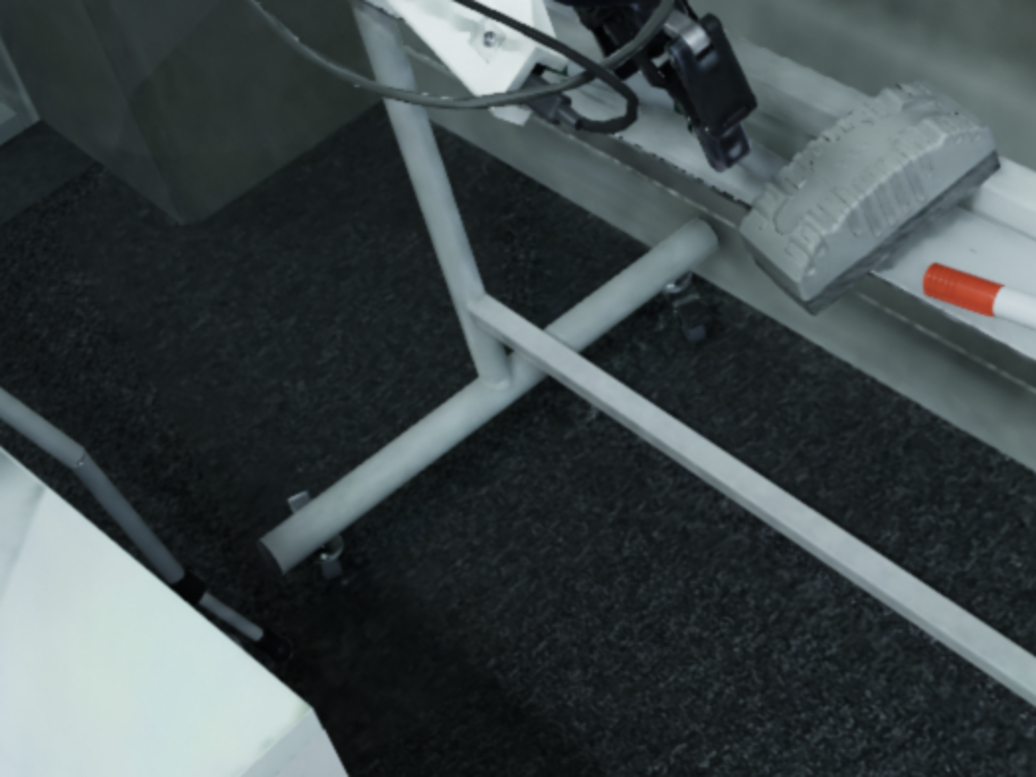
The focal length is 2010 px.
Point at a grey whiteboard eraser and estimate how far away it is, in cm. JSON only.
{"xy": [837, 200], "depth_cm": 105.8}
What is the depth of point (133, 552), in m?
1.983
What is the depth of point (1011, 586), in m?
1.716
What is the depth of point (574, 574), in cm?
183.5
